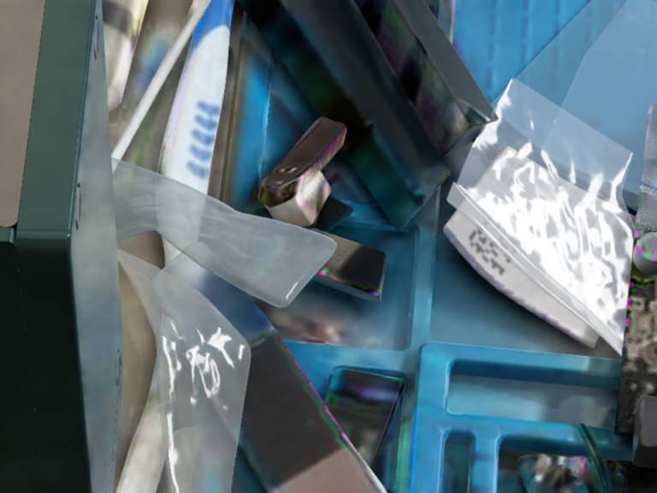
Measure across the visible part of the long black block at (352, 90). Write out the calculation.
Real size ≈ 2.1 cm
Opposite edges: (318, 115), (390, 65)
Size in the image = √((390 - 318)² + (115 - 65)²) = 88 px
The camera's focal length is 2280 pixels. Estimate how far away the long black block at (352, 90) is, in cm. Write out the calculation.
Depth = focal length × real size / size in the image = 2280 × 2.1 / 88 = 54.4 cm
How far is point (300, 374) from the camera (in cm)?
51.2
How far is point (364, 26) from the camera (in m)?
0.554
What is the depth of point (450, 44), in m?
0.544
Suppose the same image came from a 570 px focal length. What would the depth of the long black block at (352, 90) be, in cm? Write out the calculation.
Depth = focal length × real size / size in the image = 570 × 2.1 / 88 = 13.6 cm
